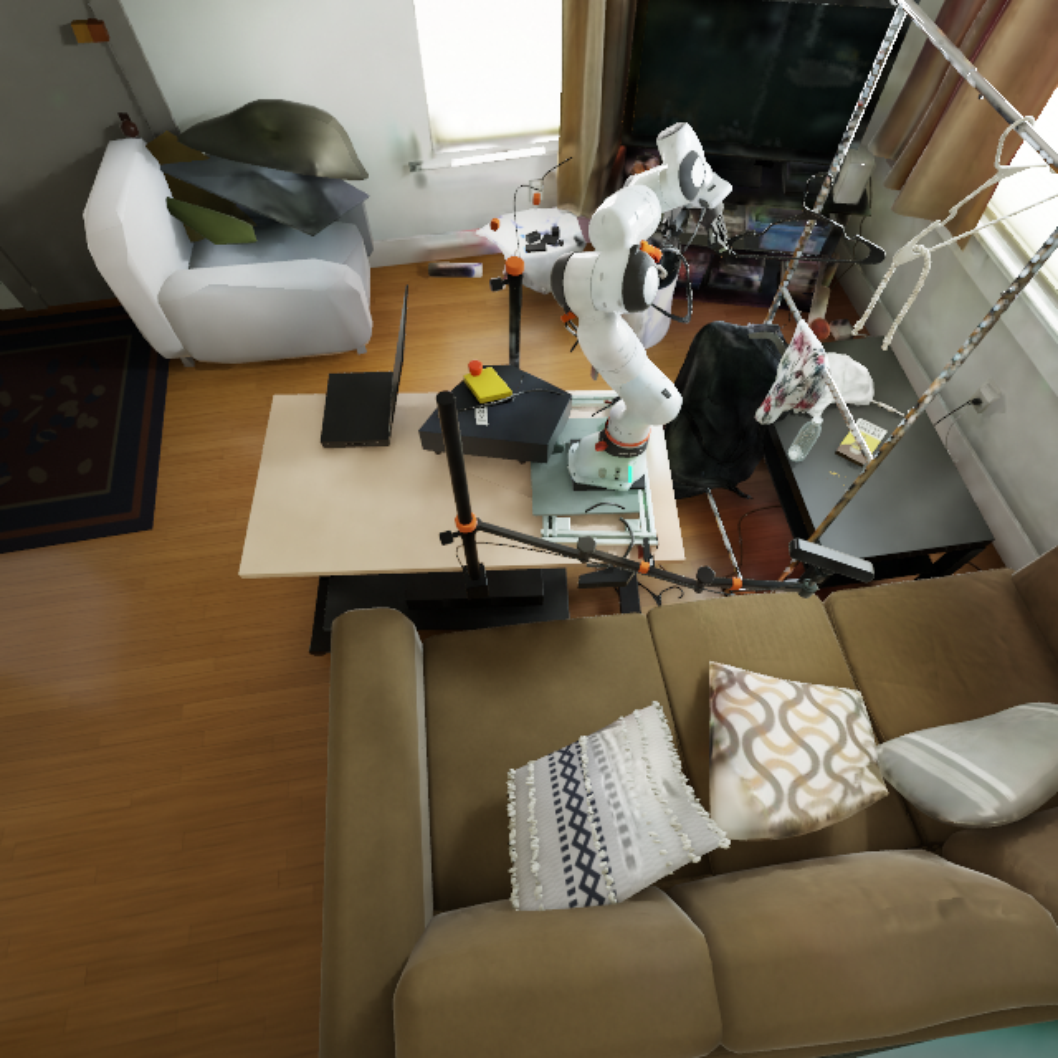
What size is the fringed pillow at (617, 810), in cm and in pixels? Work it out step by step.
Actual size ≈ 45.3 cm
Opposite edges: (510, 862), (685, 778)
Size in the image = √((685 - 510)² + (862 - 778)²) = 194 px
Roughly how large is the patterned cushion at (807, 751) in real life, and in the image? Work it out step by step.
Actual size ≈ 40.7 cm
Opposite edges: (709, 751), (875, 751)
Size in the image = 875 - 709 = 166 px
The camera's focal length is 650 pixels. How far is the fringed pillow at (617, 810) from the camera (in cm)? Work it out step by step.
Distance = focal length × actual size / size in the image = 650 × 45.3 / 194 = 151.8 cm
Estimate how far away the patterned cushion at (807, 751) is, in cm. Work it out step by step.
Distance = focal length × actual size / size in the image = 650 × 40.7 / 166 = 159.4 cm
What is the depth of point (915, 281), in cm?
285.4
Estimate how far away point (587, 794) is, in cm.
154.3
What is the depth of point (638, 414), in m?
1.539
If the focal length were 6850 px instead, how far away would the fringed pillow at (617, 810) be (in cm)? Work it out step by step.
Distance = focal length × actual size / size in the image = 6850 × 45.3 / 194 = 1599.5 cm
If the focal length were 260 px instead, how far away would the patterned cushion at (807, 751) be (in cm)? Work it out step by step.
Distance = focal length × actual size / size in the image = 260 × 40.7 / 166 = 63.7 cm
